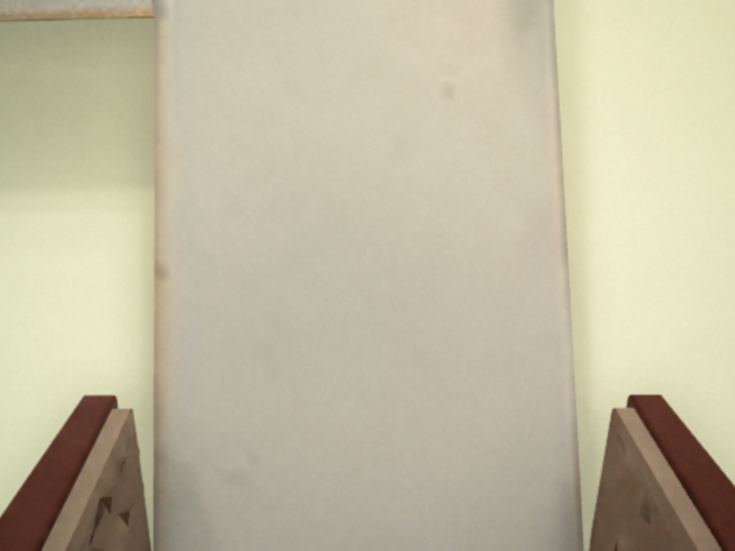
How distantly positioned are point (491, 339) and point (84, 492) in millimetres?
49

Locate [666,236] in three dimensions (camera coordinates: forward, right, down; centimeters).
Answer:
(11.7, 4.5, -0.6)

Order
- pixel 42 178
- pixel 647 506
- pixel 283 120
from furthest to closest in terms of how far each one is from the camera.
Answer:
1. pixel 42 178
2. pixel 283 120
3. pixel 647 506

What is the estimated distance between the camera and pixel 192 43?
0.096m

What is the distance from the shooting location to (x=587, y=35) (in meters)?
0.130

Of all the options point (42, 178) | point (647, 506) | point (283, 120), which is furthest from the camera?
point (42, 178)

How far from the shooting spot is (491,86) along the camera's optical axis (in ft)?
0.316

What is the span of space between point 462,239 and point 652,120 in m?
0.050

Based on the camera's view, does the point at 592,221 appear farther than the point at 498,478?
Yes

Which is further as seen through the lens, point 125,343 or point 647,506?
point 125,343

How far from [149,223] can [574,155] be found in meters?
0.066

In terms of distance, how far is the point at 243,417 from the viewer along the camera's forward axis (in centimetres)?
9.1

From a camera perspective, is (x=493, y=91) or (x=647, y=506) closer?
(x=647, y=506)

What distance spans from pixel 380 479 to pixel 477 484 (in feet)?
0.038

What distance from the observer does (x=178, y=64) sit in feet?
0.312

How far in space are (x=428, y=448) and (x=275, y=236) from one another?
3.1 cm

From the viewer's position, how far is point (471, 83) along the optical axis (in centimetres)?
9.6

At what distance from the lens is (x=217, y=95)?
0.312ft

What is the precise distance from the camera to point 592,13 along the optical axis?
0.131 m

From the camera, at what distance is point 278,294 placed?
0.093 meters

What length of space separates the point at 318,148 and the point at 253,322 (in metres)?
0.023

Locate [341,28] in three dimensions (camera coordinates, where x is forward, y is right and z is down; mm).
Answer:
(96, -3, -31)

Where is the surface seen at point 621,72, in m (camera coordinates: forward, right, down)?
(0.127, 0.042, -0.033)
